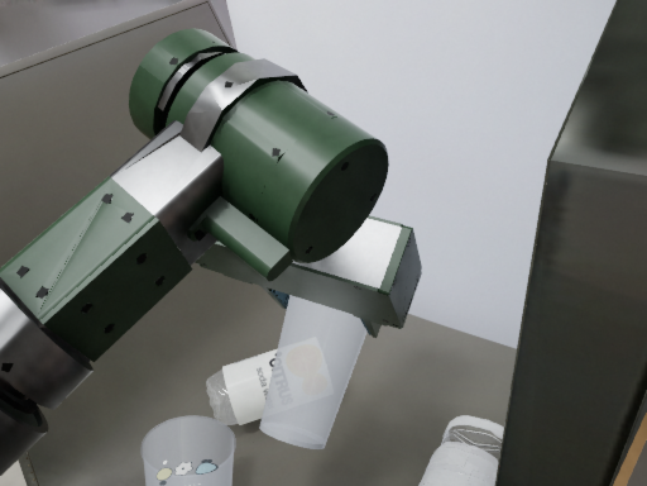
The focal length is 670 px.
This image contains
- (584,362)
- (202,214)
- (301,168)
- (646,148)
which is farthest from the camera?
(202,214)

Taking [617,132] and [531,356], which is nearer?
[617,132]

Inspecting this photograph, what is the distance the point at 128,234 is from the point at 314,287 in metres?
0.198

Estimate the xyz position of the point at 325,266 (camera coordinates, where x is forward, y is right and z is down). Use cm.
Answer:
(38.0, 0.1, 1.3)

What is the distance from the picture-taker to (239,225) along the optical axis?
9.39 inches

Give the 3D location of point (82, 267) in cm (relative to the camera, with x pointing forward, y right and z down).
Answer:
(22.2, -8.0, 0.8)

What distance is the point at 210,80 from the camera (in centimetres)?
24.4

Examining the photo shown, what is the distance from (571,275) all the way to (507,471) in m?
0.102

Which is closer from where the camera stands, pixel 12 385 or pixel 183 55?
pixel 12 385

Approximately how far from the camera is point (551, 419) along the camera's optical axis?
0.727ft

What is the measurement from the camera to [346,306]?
0.426 meters

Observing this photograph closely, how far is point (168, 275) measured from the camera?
250mm

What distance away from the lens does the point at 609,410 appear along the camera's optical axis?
0.208m

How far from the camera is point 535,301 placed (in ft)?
0.642

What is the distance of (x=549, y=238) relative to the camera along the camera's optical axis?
18.0 centimetres

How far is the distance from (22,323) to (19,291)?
14 millimetres

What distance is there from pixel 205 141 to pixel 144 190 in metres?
0.028
